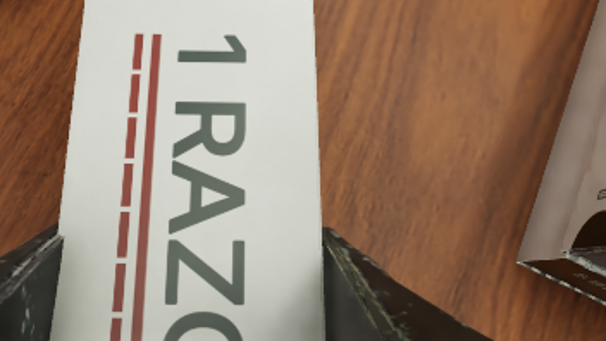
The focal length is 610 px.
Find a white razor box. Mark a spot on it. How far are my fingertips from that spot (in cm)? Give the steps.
Where the fingertips would meet: at (193, 217), depth ≈ 14.1 cm
White razor box: at (219, 45), depth ≈ 14.3 cm
Ahead = object depth − fingertip depth = 14.3 − 14.1 = 0.2 cm
Right of the fingertips ≈ 0.6 cm
Down from the fingertips ≈ -4.0 cm
Distance = √(ahead² + right² + down²) = √(0.2² + 0.6² + (-4.0)²) = 4.0 cm
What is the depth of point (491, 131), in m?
0.241
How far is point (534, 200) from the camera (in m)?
0.233
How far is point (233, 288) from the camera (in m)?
0.124
